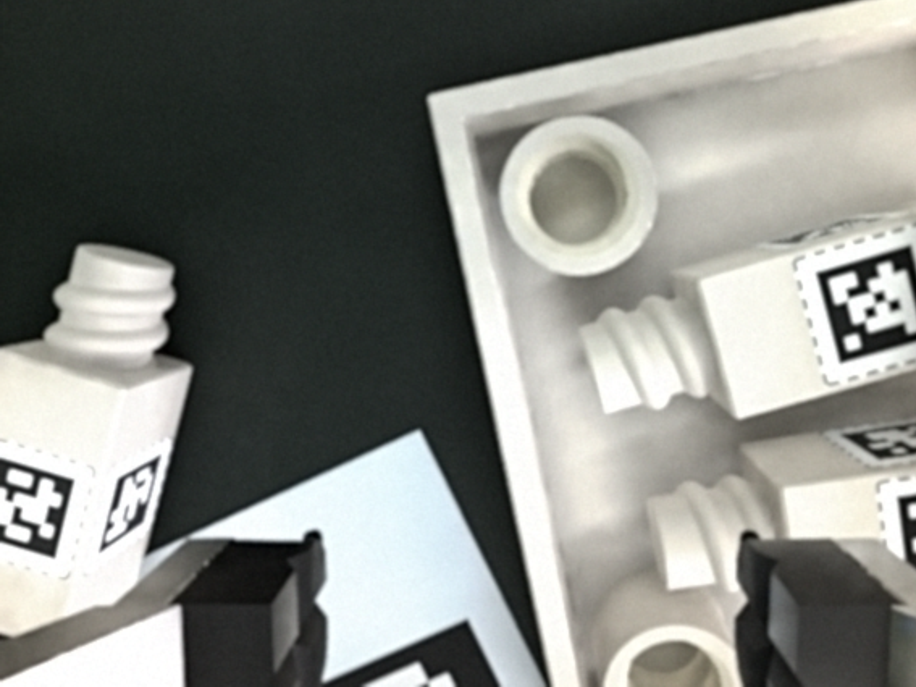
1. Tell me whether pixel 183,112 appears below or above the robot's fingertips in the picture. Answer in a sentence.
Pixel 183,112 appears above the robot's fingertips in the picture.
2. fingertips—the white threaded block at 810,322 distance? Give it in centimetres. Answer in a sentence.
It's 8.5 centimeters.
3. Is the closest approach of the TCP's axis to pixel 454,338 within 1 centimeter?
no
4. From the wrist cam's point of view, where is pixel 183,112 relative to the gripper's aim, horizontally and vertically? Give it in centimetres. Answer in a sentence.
That's 8.6 centimeters to the left and 7.4 centimeters up.
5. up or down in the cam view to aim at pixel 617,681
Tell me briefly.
In the picture, down.
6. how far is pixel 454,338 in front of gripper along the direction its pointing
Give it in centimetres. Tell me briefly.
Looks like 9.9 centimeters.
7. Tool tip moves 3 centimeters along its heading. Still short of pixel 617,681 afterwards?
yes
